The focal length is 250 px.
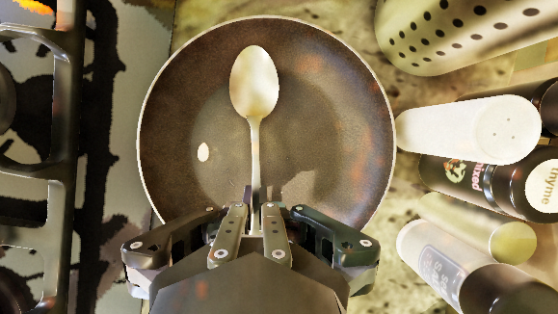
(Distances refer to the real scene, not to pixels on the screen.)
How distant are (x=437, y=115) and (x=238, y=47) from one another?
155 millimetres

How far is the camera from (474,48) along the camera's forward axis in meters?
0.165

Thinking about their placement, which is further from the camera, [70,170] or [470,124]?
[70,170]

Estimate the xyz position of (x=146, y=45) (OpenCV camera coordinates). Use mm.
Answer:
(-117, -97, 215)

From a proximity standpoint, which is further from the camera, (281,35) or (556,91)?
(281,35)

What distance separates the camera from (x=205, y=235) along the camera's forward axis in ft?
0.509

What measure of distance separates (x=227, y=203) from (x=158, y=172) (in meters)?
0.076

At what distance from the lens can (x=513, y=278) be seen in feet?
0.496

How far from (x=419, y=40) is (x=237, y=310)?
202 millimetres

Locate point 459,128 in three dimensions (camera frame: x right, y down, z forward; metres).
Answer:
(0.103, -0.016, 0.155)

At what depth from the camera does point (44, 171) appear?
177mm

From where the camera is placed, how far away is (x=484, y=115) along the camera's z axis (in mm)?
147

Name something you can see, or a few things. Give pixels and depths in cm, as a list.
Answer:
- metal spoon [250,74]: 20.6 cm
- metallic grinder [503,235]: 16.7 cm
- white spice container [462,136]: 15.3 cm

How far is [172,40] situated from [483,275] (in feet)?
0.941

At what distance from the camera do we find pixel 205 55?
0.202 metres

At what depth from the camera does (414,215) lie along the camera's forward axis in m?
0.247

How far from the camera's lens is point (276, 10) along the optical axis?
0.223 meters

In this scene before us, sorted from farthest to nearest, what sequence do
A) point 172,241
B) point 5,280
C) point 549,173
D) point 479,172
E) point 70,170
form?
point 5,280 > point 70,170 > point 479,172 > point 549,173 > point 172,241
